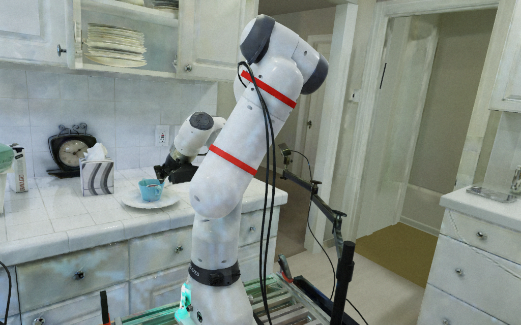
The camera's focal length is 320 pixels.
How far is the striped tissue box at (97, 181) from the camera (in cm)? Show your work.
Actual size ≈ 13.7 cm
Opposite edges: (96, 160), (98, 195)
Apparent size = √((98 - 96)² + (195 - 160)²) = 35 px
Distance from the camera = focal length × actual size / apparent size = 320 × 13.7 / 35 = 125.3 cm
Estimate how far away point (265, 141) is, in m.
0.672
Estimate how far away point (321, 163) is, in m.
2.682
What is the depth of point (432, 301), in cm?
179.7
